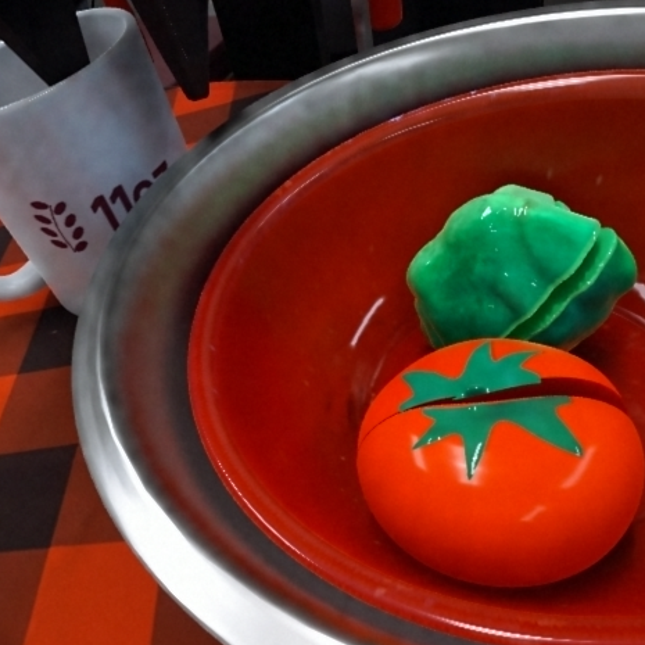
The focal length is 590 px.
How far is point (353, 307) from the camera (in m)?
0.201
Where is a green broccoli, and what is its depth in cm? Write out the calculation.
Location: (454, 291)
Edges: (423, 333), (554, 201)
Apparent size = √((554 − 423)² + (333 − 201)²) = 186 px
Physical size ≈ 5.0 cm
Depth = focal length × physical size ÷ apparent size = 590 × 5.0 ÷ 186 = 15.9 cm
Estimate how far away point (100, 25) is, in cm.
23.1
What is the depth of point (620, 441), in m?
0.116
